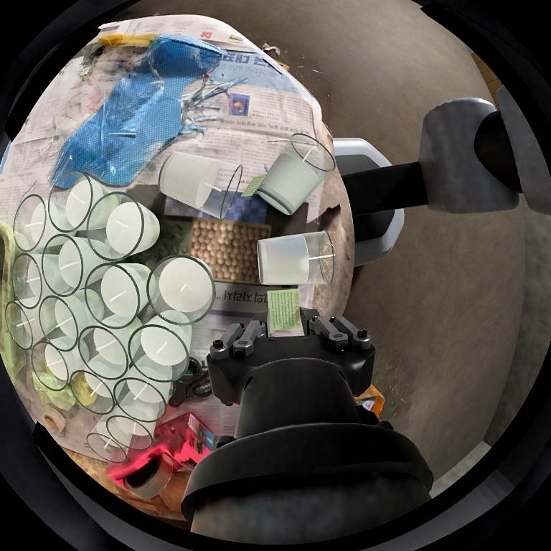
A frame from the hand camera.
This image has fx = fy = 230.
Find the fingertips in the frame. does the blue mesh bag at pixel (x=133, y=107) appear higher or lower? higher
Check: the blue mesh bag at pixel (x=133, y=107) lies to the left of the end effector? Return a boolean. true
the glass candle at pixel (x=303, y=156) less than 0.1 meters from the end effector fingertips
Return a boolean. false
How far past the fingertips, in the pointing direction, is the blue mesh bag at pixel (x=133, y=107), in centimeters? 4.4 centimeters
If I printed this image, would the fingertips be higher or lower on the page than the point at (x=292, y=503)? higher
